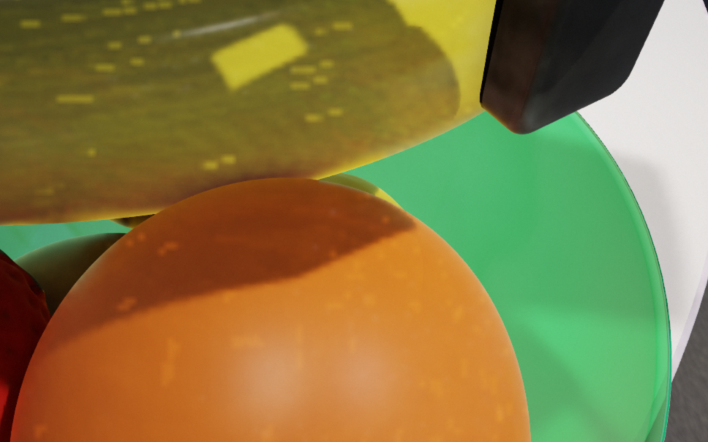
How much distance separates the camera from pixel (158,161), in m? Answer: 0.076
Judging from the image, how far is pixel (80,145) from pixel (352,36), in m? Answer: 0.039
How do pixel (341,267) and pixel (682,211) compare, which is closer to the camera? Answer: pixel (341,267)
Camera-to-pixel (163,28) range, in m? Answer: 0.071
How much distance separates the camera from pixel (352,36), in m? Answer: 0.076
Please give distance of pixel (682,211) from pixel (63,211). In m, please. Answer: 0.207
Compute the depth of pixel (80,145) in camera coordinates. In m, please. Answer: 0.072
